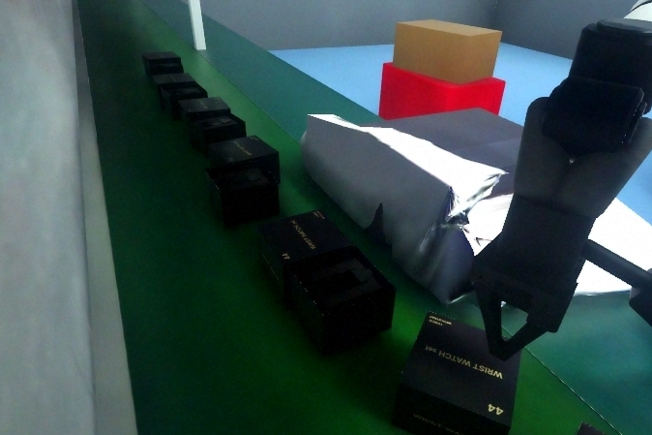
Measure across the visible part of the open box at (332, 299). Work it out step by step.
True size ≈ 11.7 cm
Endpoints: (297, 315), (385, 277)
Size in pixels = √((385 - 297)² + (315 - 277)²) = 96 px
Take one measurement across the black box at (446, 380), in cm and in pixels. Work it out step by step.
True size ≈ 9.7 cm
Endpoints: (405, 363), (513, 410)
Size in pixels = √((513 - 405)² + (410 - 363)²) = 118 px
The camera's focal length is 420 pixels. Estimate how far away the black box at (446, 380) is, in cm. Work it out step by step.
Depth = focal length · true size / size in pixels = 420 · 9.7 / 118 = 34.5 cm
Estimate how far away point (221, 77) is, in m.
1.43
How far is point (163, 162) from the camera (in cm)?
86.1
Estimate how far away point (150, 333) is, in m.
0.48
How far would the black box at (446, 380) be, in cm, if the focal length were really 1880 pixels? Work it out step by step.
Depth = focal length · true size / size in pixels = 1880 · 9.7 / 118 = 154.5 cm
